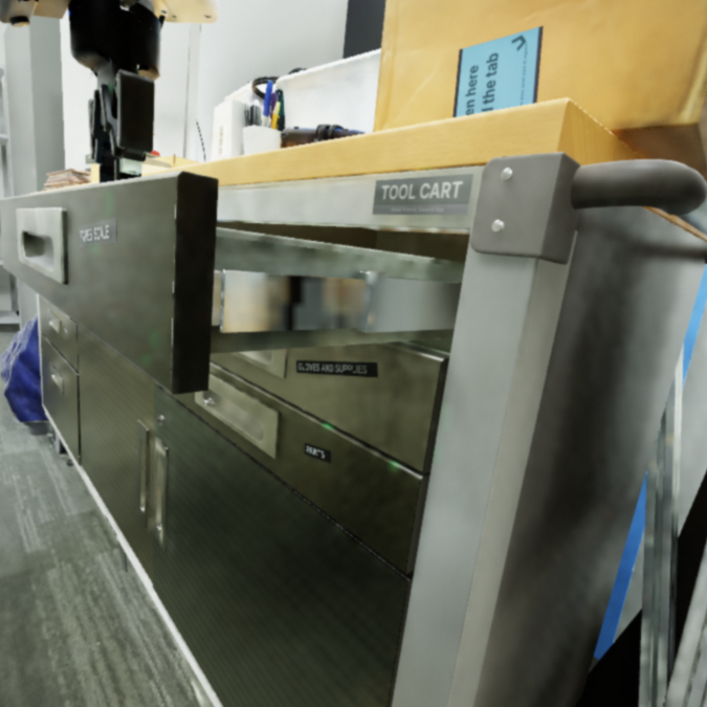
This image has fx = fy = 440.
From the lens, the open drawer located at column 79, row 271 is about 280 mm away.
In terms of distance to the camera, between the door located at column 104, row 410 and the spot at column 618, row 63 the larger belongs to the door located at column 104, row 410.
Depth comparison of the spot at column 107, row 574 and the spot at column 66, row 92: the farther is the spot at column 66, row 92.
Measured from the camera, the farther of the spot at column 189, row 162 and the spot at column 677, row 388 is the spot at column 189, row 162.
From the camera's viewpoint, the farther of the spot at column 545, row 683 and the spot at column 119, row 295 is the spot at column 545, row 683.
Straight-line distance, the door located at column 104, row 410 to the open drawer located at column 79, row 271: 861 mm.
